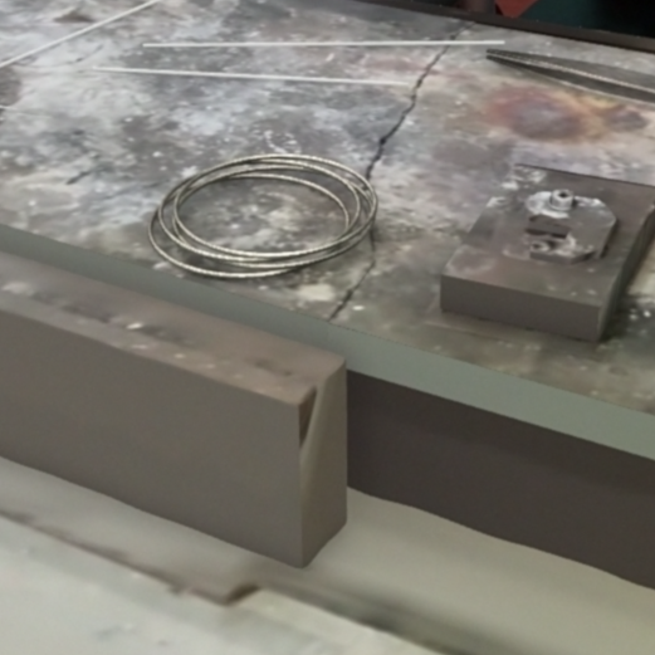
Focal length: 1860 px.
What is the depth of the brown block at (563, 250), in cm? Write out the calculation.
Real span ≈ 4.8 cm
Edges: (470, 230), (637, 266)
Apparent span = √((637 - 470)² + (266 - 230)²) = 171 px
Depth = focal length × real span / apparent span = 1860 × 4.8 / 171 = 52.2 cm
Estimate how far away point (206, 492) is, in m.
0.55
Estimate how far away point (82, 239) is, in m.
0.58
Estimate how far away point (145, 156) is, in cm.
61.8
